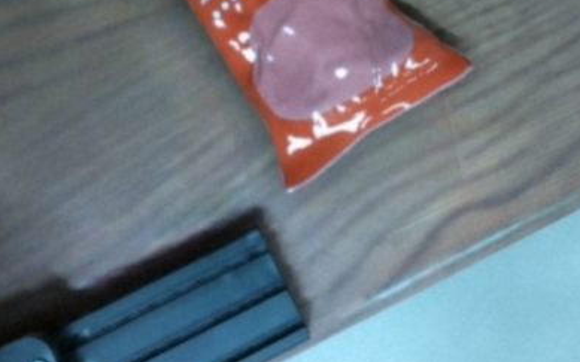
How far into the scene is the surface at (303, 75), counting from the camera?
30.9 centimeters or so.
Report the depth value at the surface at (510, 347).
108.6 centimeters from the camera.
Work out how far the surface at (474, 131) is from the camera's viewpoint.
Approximately 33.9 centimeters.
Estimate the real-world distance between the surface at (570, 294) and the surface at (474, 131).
approx 86.6 centimeters
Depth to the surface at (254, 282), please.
31.9 centimeters.
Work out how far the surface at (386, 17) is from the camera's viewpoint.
Around 31.2 centimeters.
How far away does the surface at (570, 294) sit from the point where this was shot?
Roughly 108.5 centimeters.
